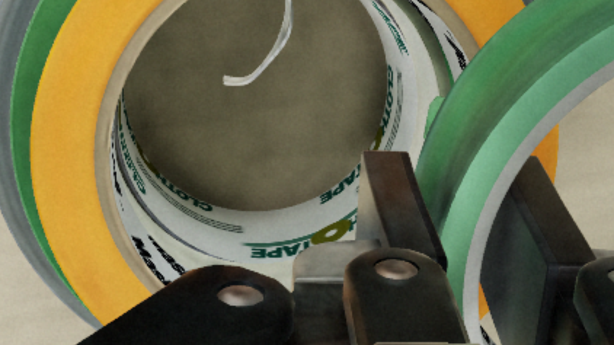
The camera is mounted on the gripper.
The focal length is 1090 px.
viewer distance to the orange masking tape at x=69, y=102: 8.2 in
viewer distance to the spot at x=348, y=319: 4.7 in
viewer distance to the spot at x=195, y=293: 4.7 in
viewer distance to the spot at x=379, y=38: 12.4 in
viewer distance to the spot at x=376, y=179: 6.1 in
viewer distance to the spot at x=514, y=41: 6.4 in
